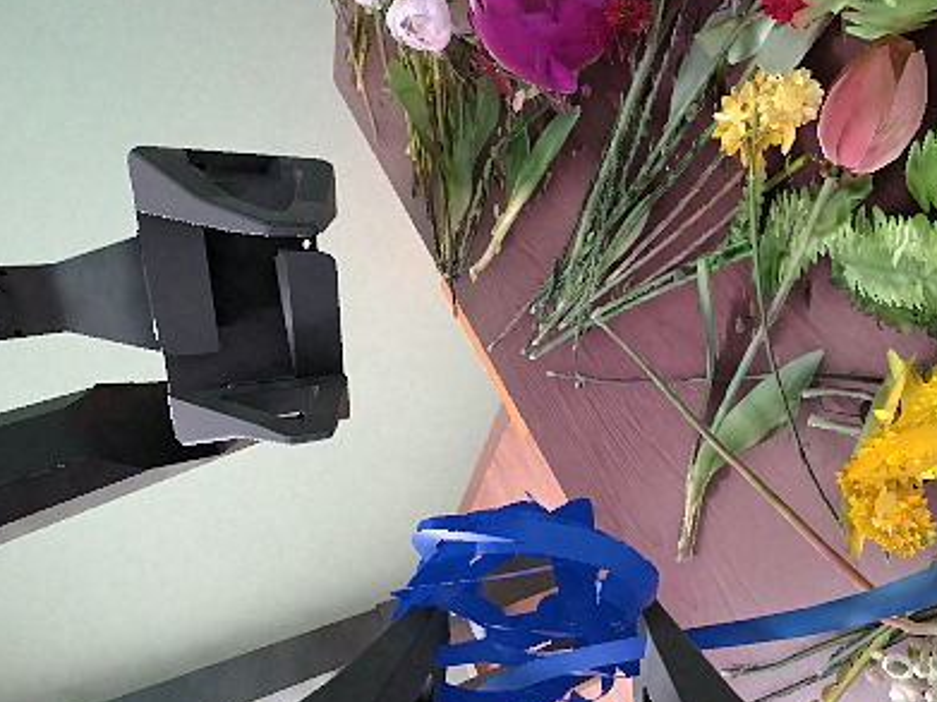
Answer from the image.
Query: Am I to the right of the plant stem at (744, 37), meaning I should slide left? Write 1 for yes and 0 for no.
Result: 0
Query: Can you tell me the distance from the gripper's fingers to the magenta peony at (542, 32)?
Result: The distance separating the magenta peony at (542, 32) from the fingertips is 12.7 inches.
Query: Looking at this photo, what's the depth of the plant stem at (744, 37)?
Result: From where the picture was taken, the plant stem at (744, 37) is about 10.3 inches away.
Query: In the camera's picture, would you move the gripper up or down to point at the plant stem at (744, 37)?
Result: For pointing at the plant stem at (744, 37), the required shift in the wrist image is up.
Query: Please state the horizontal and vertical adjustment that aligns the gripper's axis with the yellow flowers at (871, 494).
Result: In the gripper frame, pointing the fingers straight at the yellow flowers at (871, 494) calls for a shift of 4.6 inches to the right and 1.5 inches down.
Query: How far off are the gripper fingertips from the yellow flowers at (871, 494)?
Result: The distance separating the yellow flowers at (871, 494) from the fingertips is 6.4 inches.
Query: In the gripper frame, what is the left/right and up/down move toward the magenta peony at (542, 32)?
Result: In gripper coordinates, pointing the fingers straight at the magenta peony at (542, 32) calls for a shift of 0.4 inches to the left and 4.9 inches up.
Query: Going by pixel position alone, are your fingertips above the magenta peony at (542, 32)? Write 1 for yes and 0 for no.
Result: 0.
